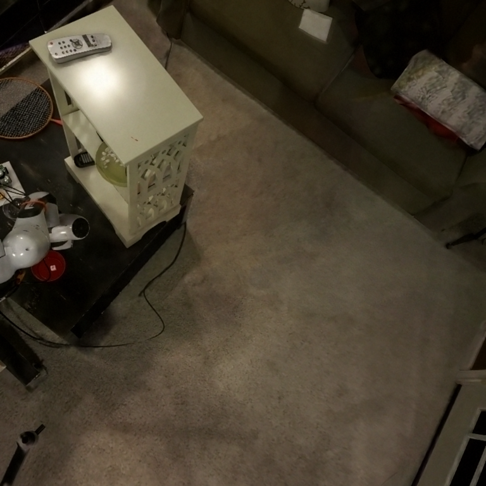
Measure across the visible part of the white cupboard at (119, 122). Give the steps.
Actual span ≈ 70.8 cm
Edge pixels: (50, 31), (179, 201)
Span in pixels = √((179 − 50)² + (201 − 31)²) = 213 px
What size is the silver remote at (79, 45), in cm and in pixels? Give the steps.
Actual span ≈ 16.1 cm
Edge pixels: (50, 53), (110, 38)
Span in pixels = √((110 − 50)² + (53 − 38)²) = 62 px
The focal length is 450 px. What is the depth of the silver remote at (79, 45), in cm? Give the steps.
Distance = focal length × actual span ÷ span in pixels = 450 × 16.1 ÷ 62 = 116.9 cm
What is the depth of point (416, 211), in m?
2.52
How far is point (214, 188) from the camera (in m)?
2.41
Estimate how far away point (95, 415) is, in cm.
196.1
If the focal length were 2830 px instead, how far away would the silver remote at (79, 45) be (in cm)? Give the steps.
Distance = focal length × actual span ÷ span in pixels = 2830 × 16.1 ÷ 62 = 734.9 cm
